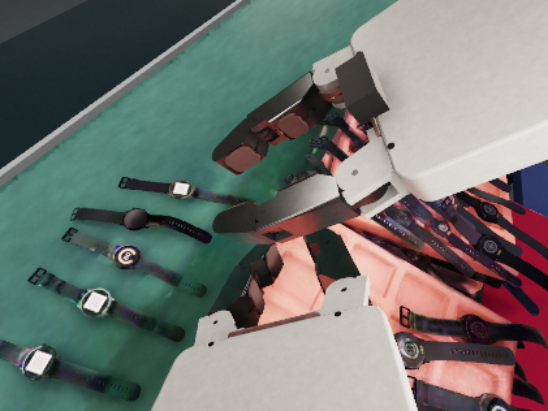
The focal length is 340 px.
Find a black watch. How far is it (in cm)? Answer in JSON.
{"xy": [137, 221], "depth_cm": 59.3}
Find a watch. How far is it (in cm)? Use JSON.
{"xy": [435, 225], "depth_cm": 58.0}
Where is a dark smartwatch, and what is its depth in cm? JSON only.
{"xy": [415, 354], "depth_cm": 41.5}
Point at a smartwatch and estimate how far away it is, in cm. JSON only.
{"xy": [341, 154], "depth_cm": 65.1}
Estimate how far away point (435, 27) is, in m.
0.236
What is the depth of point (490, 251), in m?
0.569
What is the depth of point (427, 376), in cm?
41.0
